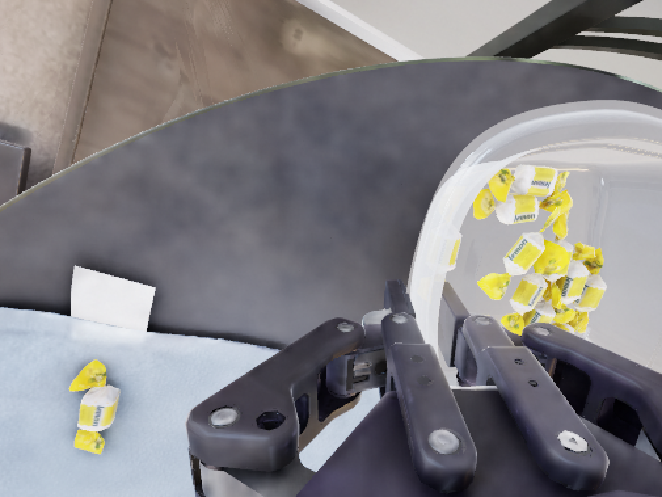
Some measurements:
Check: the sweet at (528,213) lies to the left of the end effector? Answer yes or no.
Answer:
no
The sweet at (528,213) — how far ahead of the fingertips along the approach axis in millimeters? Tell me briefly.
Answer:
Something like 35 millimetres.
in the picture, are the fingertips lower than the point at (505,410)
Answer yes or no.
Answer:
No.
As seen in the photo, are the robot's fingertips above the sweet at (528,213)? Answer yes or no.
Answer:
No.
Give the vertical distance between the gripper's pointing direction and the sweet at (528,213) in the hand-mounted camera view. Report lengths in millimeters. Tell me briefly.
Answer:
Moving 32 millimetres up aligns it.
